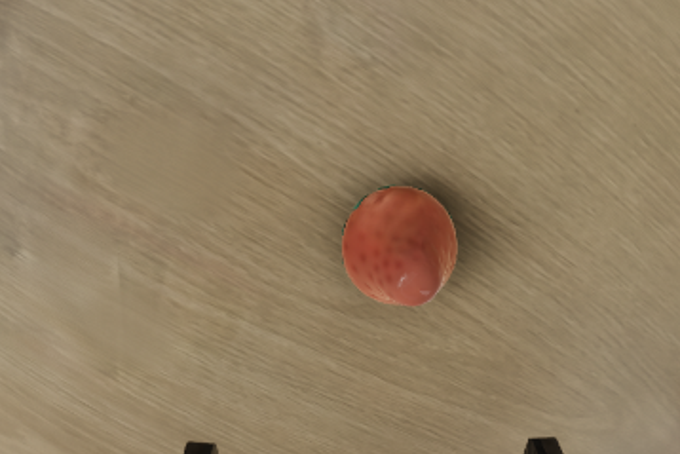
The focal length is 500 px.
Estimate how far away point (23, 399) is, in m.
0.244
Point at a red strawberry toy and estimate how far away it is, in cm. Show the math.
Position in the image: (397, 232)
Opposite edges: (341, 245), (457, 245)
Apparent size = 457 - 341 = 116 px
Real size: about 4.2 cm
Depth = focal length * real size / apparent size = 500 * 4.2 / 116 = 18.1 cm
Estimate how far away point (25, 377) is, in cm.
23.6
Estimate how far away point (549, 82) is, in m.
0.175
